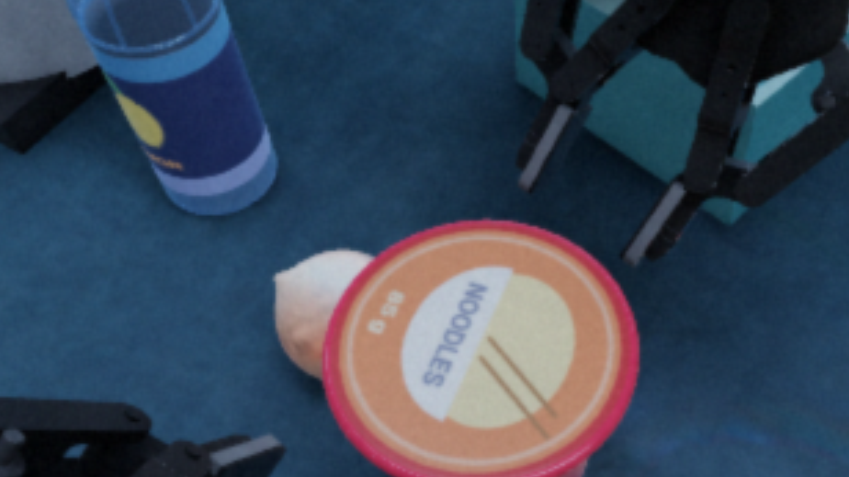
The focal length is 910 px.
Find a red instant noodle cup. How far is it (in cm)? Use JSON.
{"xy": [469, 307], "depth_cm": 32.5}
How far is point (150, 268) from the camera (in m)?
0.49
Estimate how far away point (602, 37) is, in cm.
31.7
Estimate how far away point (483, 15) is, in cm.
60.4
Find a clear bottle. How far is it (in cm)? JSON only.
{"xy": [169, 84], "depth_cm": 42.9}
